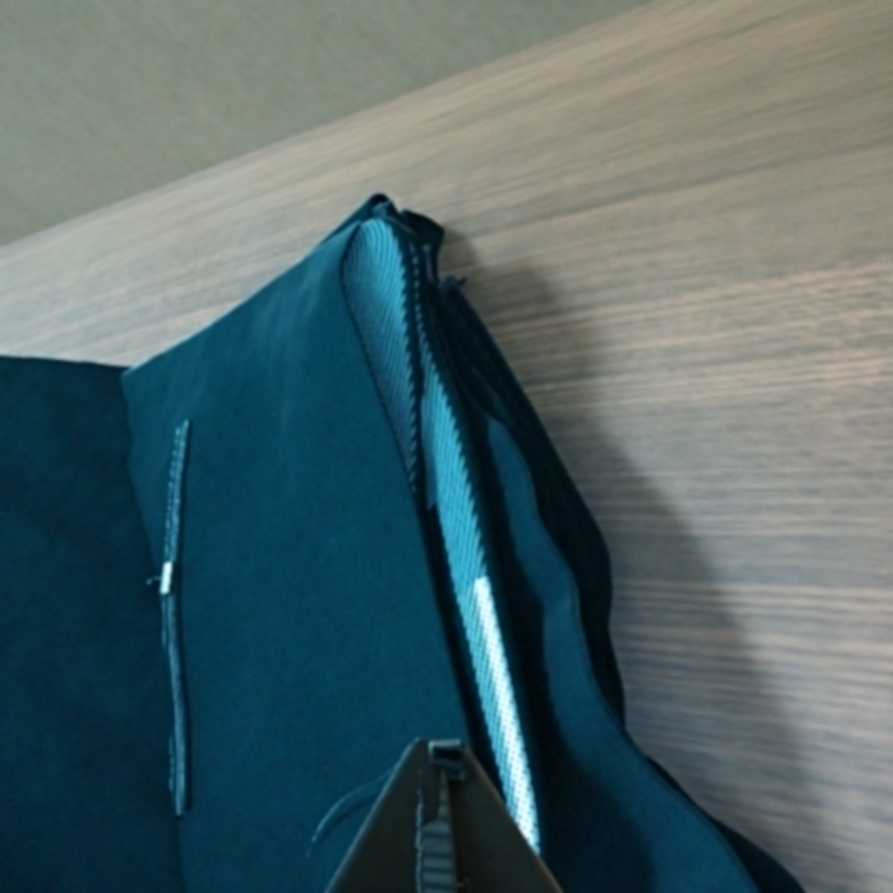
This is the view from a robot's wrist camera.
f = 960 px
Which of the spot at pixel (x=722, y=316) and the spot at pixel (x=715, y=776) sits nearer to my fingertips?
spot at pixel (x=715, y=776)
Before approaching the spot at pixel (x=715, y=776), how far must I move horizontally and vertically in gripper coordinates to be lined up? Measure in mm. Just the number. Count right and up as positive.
(68, -90)
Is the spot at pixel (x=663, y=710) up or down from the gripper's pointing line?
down
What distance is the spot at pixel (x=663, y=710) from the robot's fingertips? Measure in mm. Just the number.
157
